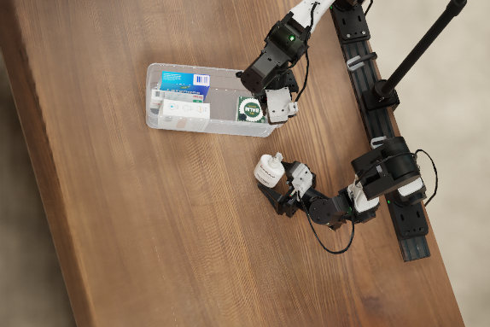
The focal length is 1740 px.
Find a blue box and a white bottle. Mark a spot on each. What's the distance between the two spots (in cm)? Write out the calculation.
Blue box: at (201, 85), depth ≈ 396.5 cm
White bottle: at (264, 177), depth ≈ 397.2 cm
Difference in the image plane ≈ 25.2 cm
Depth difference = 397.2 - 396.5 = 0.7 cm
Distance = √(difference in the image plane² + depth difference²) = √(25.2² + 0.7²) = 25.2 cm
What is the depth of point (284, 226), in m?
3.989
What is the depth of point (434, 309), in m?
4.001
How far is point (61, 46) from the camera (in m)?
4.013
